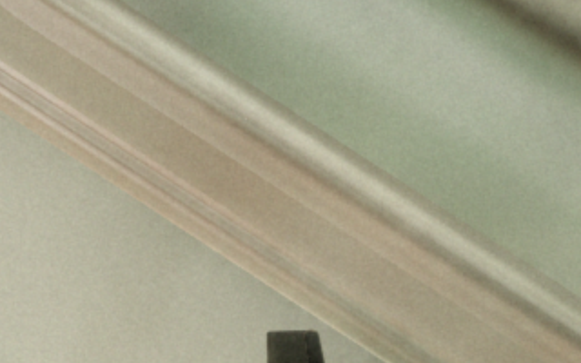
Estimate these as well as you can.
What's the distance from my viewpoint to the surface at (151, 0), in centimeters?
25.5 cm
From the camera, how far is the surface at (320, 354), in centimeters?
15.5 cm
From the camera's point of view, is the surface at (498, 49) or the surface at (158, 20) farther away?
The surface at (498, 49)
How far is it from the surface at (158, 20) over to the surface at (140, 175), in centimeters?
3.2 cm
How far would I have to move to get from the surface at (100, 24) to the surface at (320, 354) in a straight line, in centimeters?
11.1 cm
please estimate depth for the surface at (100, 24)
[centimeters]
24.4 cm
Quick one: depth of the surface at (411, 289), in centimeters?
24.7 cm
